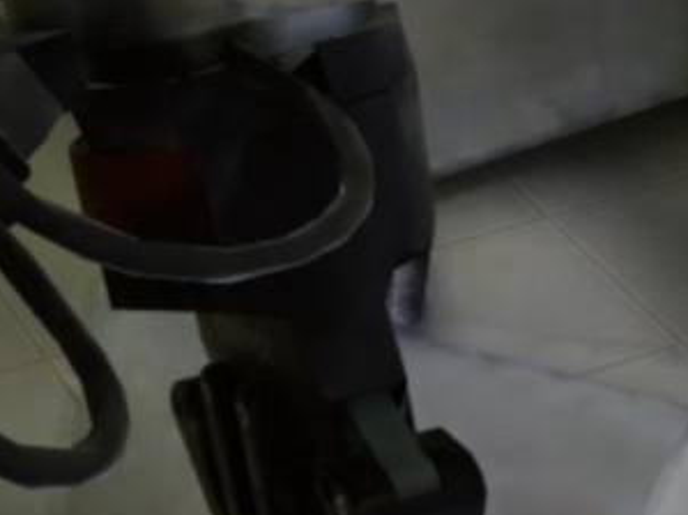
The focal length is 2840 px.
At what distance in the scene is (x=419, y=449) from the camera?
0.55 meters

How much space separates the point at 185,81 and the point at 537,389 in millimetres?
520

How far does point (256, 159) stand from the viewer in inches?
21.85

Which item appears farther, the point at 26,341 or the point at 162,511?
the point at 26,341

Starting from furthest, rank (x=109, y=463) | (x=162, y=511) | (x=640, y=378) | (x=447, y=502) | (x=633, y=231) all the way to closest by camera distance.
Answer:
(x=633, y=231) > (x=640, y=378) > (x=162, y=511) > (x=447, y=502) > (x=109, y=463)

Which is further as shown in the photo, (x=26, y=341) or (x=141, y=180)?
(x=26, y=341)

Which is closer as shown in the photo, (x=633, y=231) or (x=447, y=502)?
(x=447, y=502)

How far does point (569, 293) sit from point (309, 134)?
576 millimetres

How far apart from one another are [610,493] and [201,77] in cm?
44.9

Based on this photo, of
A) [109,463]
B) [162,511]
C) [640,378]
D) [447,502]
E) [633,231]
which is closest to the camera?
[109,463]

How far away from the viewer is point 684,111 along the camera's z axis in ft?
4.08

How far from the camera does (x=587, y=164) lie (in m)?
1.21

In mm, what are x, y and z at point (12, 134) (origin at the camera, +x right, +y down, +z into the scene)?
(-59, -22, 506)

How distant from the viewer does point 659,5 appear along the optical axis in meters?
1.18

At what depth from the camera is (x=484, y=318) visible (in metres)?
1.11

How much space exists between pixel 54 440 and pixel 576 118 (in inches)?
10.89

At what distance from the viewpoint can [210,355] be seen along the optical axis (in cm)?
62.5

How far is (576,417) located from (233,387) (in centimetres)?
44.2

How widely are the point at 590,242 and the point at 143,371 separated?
0.667 ft

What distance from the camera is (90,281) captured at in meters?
1.14

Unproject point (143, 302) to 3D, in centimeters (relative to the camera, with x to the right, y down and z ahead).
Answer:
(-4.0, 0.9, 57.5)

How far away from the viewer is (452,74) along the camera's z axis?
3.748 ft

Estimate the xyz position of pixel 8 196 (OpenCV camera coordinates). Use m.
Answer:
(-0.051, -0.009, 0.435)
